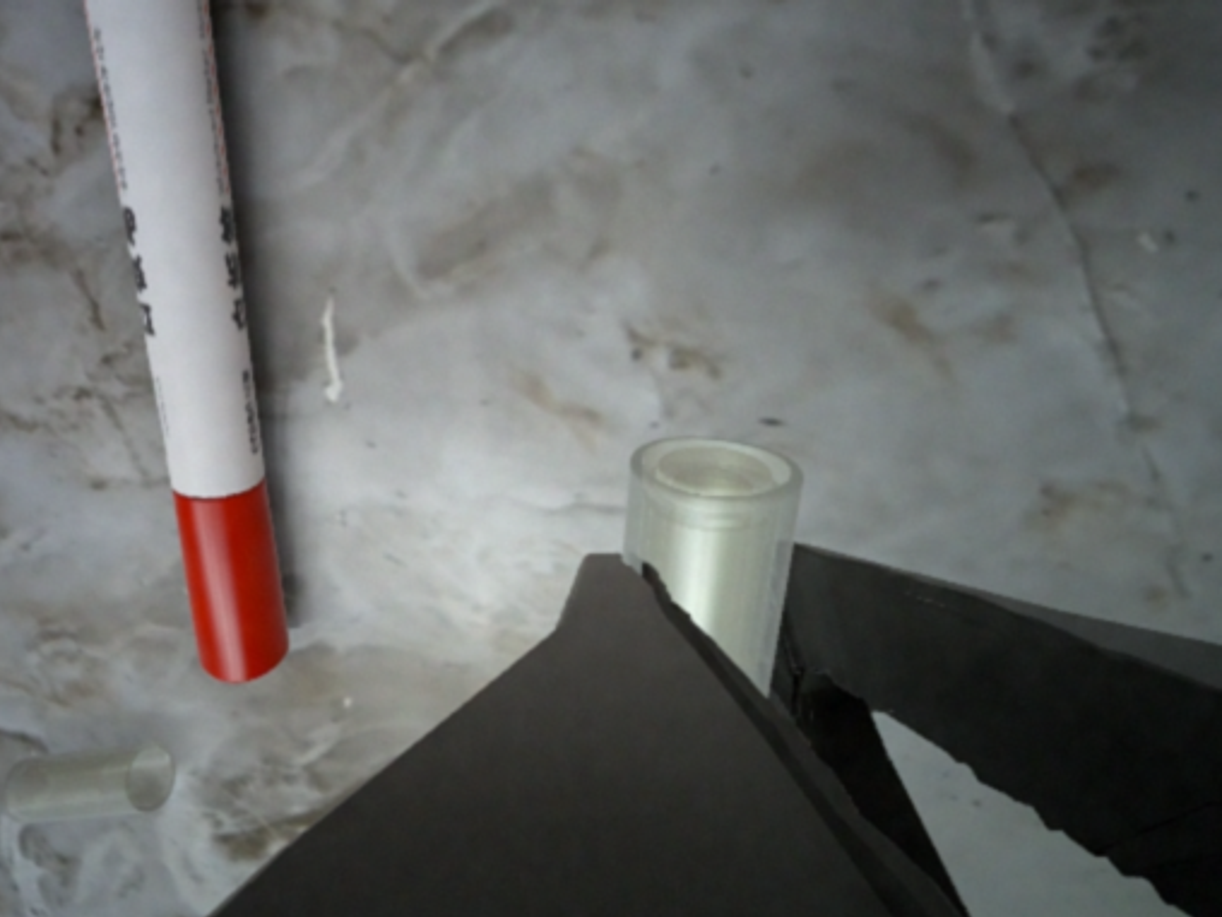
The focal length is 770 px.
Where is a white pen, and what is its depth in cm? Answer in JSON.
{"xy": [145, 42], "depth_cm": 10.1}
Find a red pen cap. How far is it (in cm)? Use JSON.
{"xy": [222, 578], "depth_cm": 13.5}
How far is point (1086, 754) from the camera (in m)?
0.035
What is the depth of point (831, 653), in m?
0.059
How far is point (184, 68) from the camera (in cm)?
10.5
